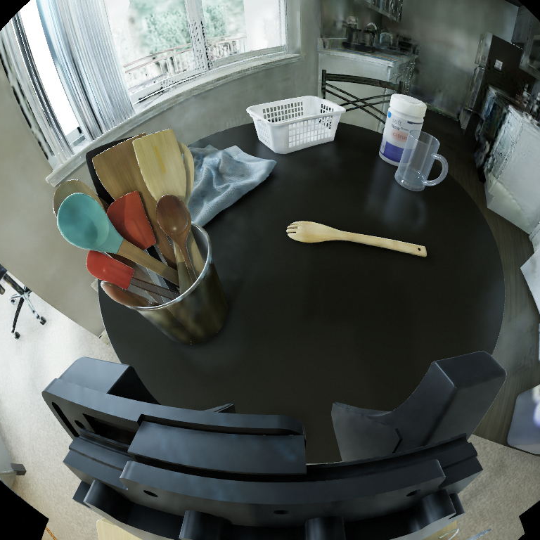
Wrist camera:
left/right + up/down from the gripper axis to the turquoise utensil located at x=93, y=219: left by 22 cm; up by 11 cm
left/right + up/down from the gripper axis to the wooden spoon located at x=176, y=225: left by 14 cm; up by 9 cm
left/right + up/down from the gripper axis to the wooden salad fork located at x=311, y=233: right by 6 cm; up by 4 cm
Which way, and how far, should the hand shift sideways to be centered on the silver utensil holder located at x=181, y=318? left by 13 cm
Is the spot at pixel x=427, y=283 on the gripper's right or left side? right
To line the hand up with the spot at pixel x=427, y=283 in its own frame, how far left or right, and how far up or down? right by 29 cm; down by 3 cm
